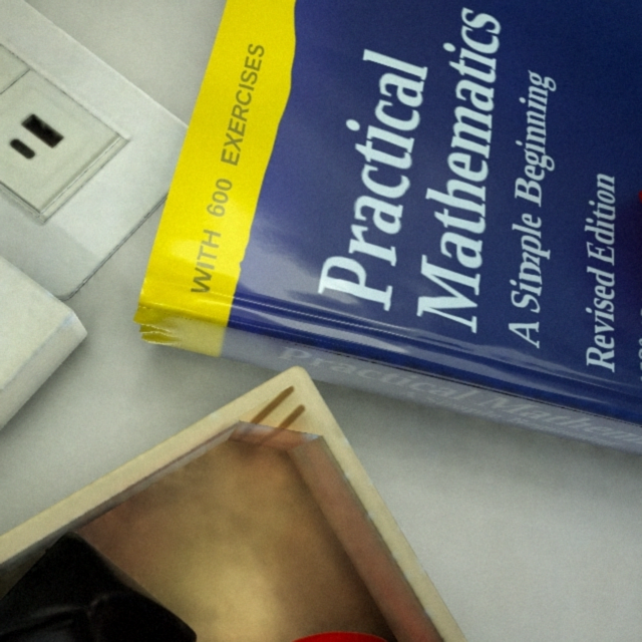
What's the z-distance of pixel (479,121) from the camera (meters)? 0.193 m
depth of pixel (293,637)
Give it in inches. 7.2 in
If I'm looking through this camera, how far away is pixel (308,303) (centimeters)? 16.4 cm
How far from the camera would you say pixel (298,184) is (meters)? 0.174 m
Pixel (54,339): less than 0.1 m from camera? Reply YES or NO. NO
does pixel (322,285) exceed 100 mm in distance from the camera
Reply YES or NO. YES
